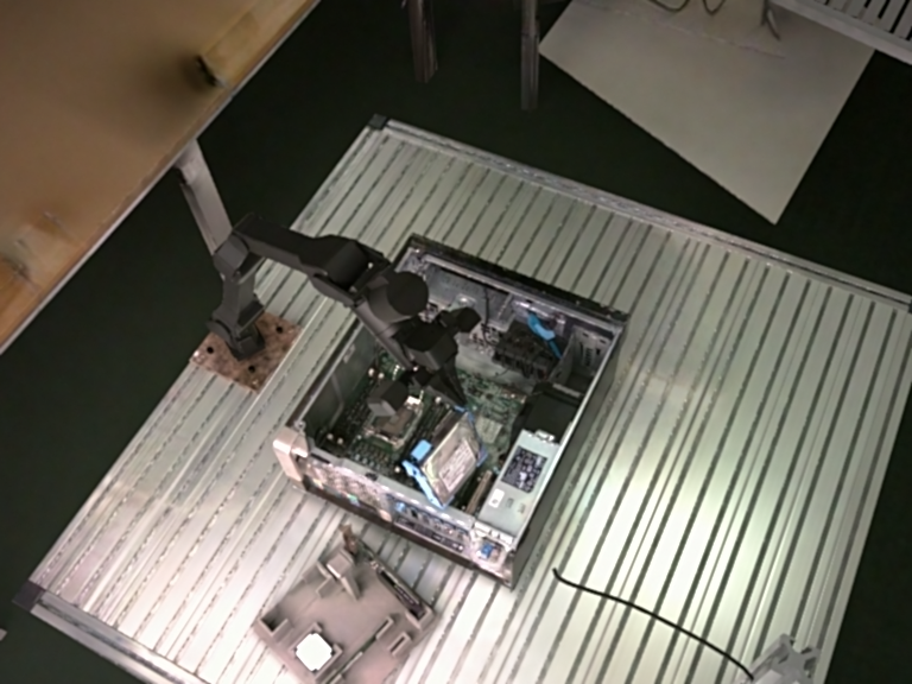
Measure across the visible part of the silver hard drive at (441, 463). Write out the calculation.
Real span ≈ 11.6 cm
Opposite edges: (422, 488), (473, 423)
Span in pixels = √((473 − 422)² + (488 − 423)²) = 83 px
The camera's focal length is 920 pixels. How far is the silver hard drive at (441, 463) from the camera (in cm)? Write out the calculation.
Distance = focal length × real span ÷ span in pixels = 920 × 11.6 ÷ 83 = 128.6 cm
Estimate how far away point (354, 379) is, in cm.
162.2
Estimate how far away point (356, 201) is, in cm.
190.4
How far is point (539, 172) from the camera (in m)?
1.921
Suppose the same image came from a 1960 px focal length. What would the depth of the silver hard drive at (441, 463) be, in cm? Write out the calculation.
Distance = focal length × real span ÷ span in pixels = 1960 × 11.6 ÷ 83 = 273.9 cm
